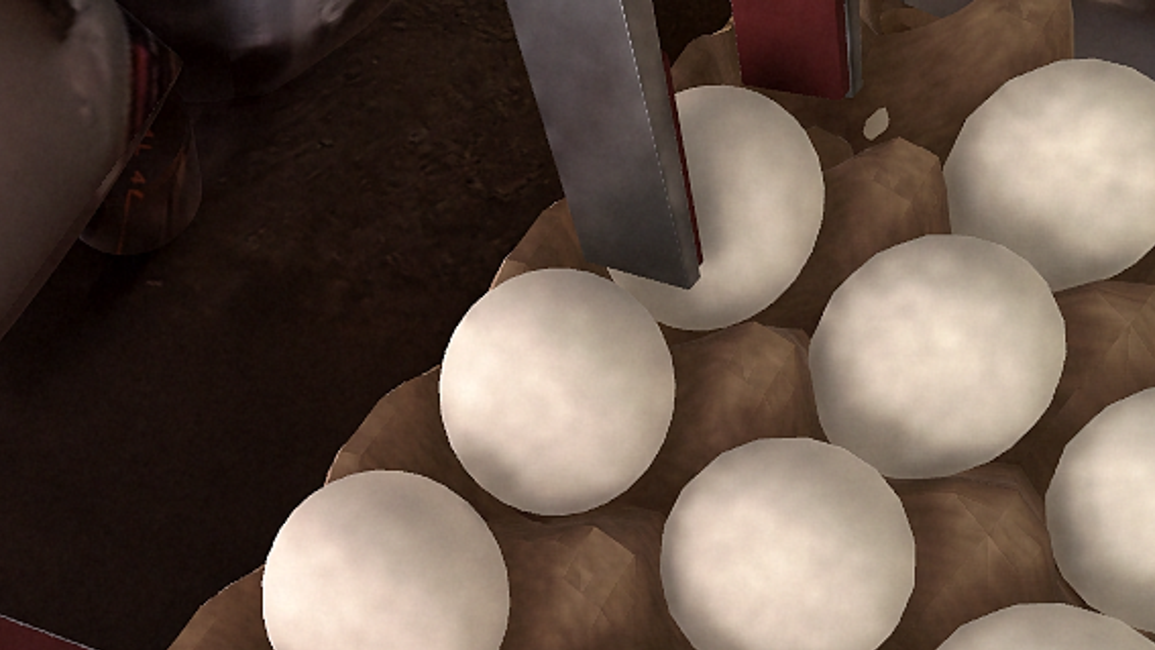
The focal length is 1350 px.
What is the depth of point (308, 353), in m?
1.482
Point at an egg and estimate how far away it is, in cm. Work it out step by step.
Pixel: (522, 392)
Opposite edges: (557, 268), (557, 515)
Size in the image = 515 - 268 = 247 px
True size: about 4.4 cm
Distance from the camera = focal length * true size / size in the image = 1350 * 4.4 / 247 = 24.0 cm
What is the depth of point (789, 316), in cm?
27.4
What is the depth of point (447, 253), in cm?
152.0
